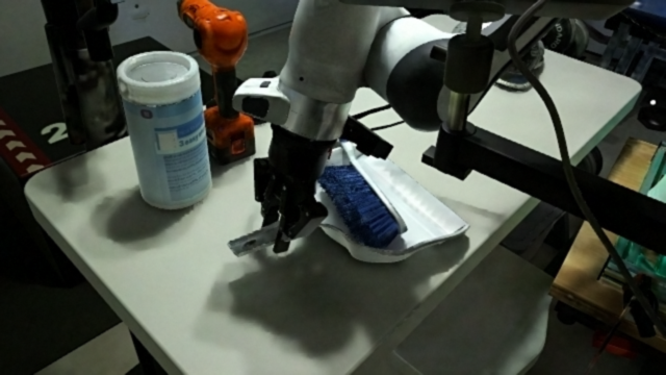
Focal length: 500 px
1. i need the depth for the surface at x=214, y=115
85.7 cm
2. Range to the surface at x=79, y=54?
82.6 cm
3. Estimate the camera's range to the surface at x=347, y=44.
50.9 cm
4. Tell me: the surface at x=207, y=256 or the surface at x=351, y=68, which is nearer the camera?
the surface at x=351, y=68
5. I need to know: is the surface at x=478, y=74 nearer the camera than the surface at x=609, y=110 is?
yes
6. Kindly provide the distance between the surface at x=609, y=110 and the surface at x=79, y=54.
105.5 cm
